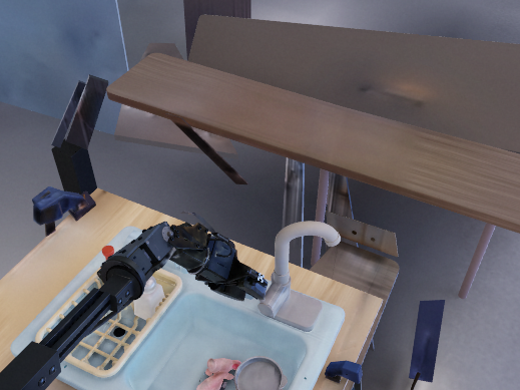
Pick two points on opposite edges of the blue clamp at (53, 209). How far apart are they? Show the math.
Actual span ~ 8.4 cm
Endpoints: (36, 223), (76, 193)
Span in the image = sqrt((76 - 36)**2 + (223 - 193)**2) = 50 px
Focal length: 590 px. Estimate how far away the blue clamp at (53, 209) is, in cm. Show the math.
Depth = focal length * actual span / span in the image = 590 * 8.4 / 50 = 99.1 cm
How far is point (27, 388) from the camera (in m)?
0.492
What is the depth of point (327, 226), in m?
0.775
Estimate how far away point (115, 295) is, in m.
0.594
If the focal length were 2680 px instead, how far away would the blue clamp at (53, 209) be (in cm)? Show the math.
Depth = focal length * actual span / span in the image = 2680 * 8.4 / 50 = 450.2 cm
